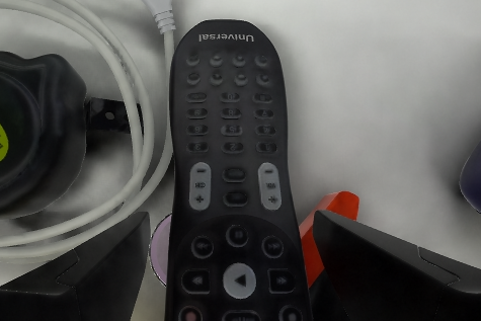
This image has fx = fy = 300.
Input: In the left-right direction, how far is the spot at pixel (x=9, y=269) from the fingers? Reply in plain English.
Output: 10.1 centimeters to the left to line up with the spot at pixel (x=9, y=269).
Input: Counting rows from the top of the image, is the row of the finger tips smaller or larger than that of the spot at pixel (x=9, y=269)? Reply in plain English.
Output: The row number is smaller for the finger tips.
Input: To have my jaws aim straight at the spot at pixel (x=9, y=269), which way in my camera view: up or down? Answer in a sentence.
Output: Head down to aim at the spot at pixel (x=9, y=269).
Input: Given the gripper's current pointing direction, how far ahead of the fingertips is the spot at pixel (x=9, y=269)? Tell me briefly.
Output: Something like 2.0 centimeters.
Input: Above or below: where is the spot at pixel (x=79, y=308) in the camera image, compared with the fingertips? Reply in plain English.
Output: In the camera image, the spot at pixel (x=79, y=308) is below the fingertips.
